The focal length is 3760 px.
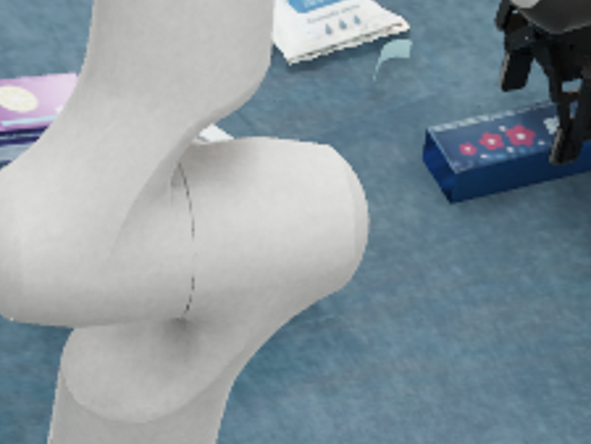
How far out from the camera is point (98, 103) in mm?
2285

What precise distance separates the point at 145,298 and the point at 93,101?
130 mm

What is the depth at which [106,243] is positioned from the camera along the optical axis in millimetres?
2296

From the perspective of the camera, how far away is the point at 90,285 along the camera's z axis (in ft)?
7.567

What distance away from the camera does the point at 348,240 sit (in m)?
2.358

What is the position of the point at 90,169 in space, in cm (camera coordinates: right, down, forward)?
(-12.5, -3.2, 228.8)

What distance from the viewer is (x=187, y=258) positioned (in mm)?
2319

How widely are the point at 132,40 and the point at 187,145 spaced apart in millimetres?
78

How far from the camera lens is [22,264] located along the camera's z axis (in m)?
2.295

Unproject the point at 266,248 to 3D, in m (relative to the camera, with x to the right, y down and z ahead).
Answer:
(-0.018, 0.016, 2.334)

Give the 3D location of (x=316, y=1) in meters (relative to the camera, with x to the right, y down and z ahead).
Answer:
(0.017, -0.179, 3.047)

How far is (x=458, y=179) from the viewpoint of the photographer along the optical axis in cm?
291.1

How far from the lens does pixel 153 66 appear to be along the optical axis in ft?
7.400

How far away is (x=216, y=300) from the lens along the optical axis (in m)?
2.346
